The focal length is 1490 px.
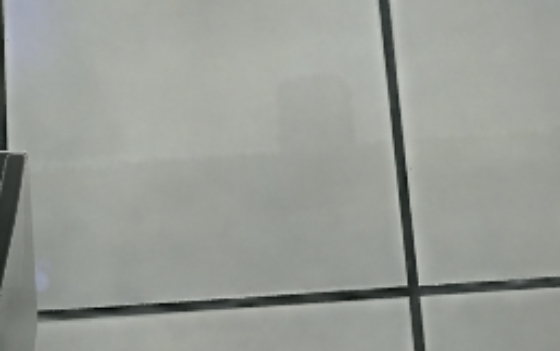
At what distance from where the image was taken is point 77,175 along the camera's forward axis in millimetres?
754

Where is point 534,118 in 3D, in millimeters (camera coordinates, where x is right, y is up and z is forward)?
(128, 29, 763)

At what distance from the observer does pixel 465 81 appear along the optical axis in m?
0.766

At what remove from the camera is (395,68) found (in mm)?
768

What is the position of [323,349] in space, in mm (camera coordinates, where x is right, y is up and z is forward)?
(21, -85, 739)

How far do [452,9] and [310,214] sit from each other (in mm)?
130

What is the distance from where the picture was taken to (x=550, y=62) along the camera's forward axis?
0.769m

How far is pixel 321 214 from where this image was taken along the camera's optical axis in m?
0.752

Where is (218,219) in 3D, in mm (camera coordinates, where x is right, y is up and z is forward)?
(-31, -22, 751)

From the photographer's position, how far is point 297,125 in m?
0.761

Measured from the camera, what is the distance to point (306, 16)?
2.531 ft

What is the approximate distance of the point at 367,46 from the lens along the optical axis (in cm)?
76.9

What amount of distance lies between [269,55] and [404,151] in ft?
0.277

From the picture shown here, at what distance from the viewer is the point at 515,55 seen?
769 mm
